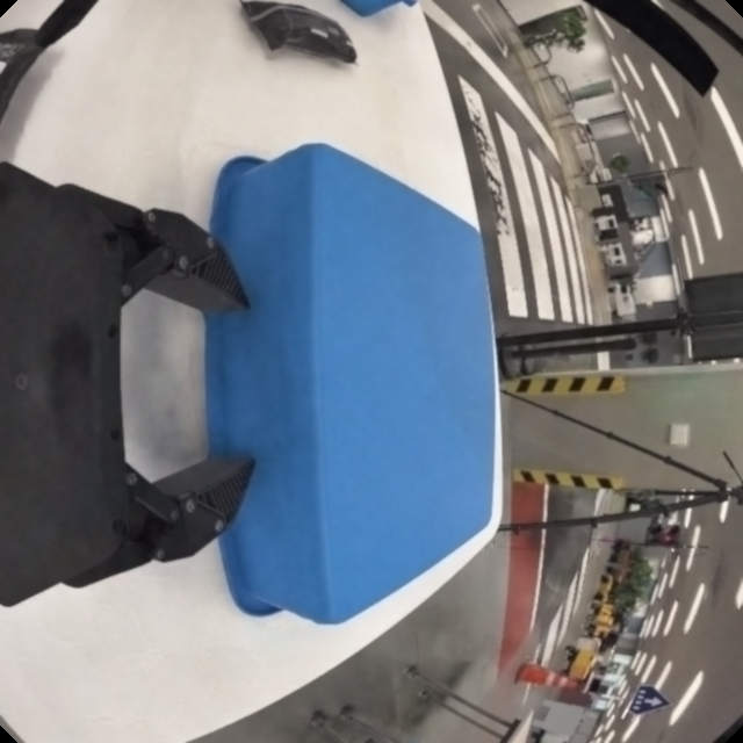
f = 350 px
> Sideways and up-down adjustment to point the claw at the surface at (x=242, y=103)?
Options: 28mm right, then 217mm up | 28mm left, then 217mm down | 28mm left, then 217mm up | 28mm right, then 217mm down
28mm left, then 217mm up
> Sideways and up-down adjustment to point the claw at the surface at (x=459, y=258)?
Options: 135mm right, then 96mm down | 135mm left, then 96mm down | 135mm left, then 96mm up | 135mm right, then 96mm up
135mm right, then 96mm up
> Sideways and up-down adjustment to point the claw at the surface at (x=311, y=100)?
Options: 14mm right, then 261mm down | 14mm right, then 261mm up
14mm right, then 261mm up
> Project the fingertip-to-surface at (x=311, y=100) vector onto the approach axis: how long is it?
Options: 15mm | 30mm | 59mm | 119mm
59mm
